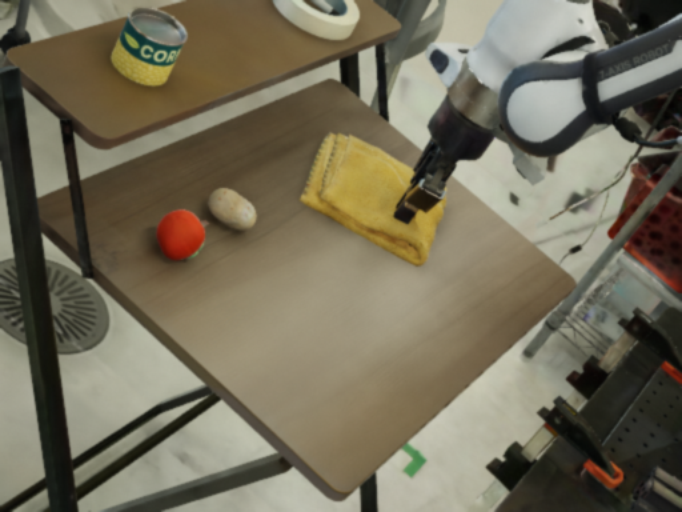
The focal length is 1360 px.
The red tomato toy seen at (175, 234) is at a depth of 5 feet.
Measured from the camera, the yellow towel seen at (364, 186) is 6 feet away.
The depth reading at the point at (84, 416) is 7 feet.
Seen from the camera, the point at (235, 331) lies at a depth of 5 feet.
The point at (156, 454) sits 7 feet from the camera.
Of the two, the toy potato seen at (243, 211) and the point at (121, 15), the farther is the point at (121, 15).
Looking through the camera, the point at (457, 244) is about 6 feet away.
